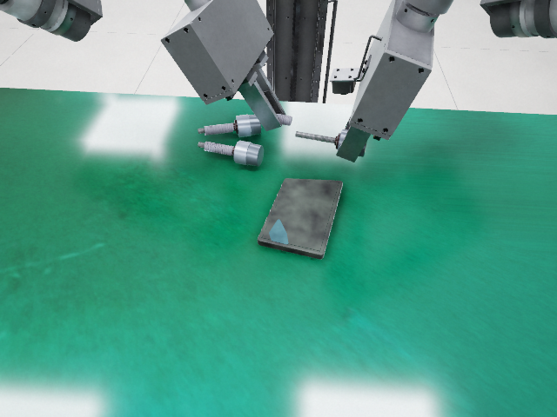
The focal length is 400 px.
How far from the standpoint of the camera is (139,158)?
56.6cm

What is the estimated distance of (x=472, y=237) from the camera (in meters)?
0.480

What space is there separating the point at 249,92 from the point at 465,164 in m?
0.322

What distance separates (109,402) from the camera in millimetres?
352

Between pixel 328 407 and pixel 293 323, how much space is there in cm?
8.4

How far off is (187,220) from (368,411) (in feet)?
0.952

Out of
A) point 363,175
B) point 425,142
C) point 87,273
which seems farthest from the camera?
point 425,142

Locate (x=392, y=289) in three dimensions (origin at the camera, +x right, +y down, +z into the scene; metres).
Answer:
(0.124, 0.088, 0.431)

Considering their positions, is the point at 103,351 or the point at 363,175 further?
the point at 363,175

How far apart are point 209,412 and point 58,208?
32.0 cm

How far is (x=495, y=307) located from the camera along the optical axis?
419 millimetres

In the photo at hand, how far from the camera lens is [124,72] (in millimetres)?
2122

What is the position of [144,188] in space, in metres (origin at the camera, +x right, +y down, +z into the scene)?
(-0.178, -0.027, 0.528)

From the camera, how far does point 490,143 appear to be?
1.967ft

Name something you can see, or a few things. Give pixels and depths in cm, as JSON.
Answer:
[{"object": "grey metal cylinder", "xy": [325, 139], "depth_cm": 51.2}, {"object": "dark grey rectangular slab", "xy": [299, 228], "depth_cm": 47.2}]

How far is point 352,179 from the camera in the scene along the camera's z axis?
21.42 inches

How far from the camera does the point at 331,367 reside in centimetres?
37.5

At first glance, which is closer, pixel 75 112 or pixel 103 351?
pixel 103 351
